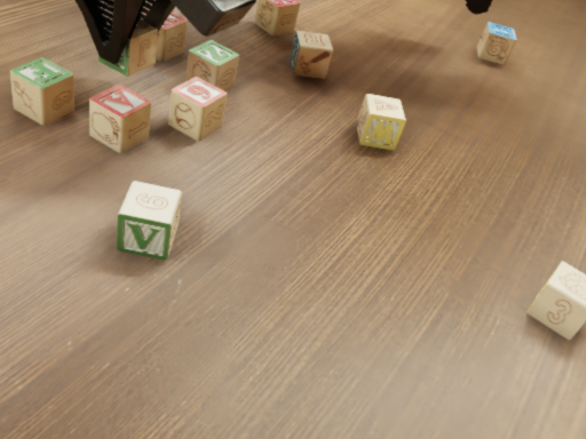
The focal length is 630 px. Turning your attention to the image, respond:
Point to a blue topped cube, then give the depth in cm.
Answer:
[504,37], 65.3 cm

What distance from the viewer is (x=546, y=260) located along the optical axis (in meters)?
0.441

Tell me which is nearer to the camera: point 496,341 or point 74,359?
point 74,359

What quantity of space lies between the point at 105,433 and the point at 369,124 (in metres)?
0.302

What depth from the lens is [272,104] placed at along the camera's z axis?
51.7 cm

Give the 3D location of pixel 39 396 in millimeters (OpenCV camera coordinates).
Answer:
(-117, 81, 289)

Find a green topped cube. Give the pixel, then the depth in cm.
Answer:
(44, 100), 42.0 cm

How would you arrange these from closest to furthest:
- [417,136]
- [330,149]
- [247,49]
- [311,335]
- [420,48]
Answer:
[311,335], [330,149], [417,136], [247,49], [420,48]

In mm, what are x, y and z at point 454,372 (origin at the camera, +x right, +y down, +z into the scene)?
(90, 85, 350)

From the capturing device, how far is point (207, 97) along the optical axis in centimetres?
44.8

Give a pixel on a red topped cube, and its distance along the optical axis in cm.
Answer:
(191, 98), 44.3 cm

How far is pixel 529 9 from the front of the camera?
822 millimetres

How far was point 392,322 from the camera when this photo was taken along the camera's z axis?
14.46 inches

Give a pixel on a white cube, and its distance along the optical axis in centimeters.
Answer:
(559,300), 37.7 centimeters

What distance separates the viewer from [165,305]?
13.46 inches

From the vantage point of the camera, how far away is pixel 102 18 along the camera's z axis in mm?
439

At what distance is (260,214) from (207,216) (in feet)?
0.116

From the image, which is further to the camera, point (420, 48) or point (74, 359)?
point (420, 48)

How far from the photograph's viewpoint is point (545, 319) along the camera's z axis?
38.9 centimetres

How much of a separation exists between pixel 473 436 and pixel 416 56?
42.7cm

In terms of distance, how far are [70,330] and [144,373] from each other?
0.045m
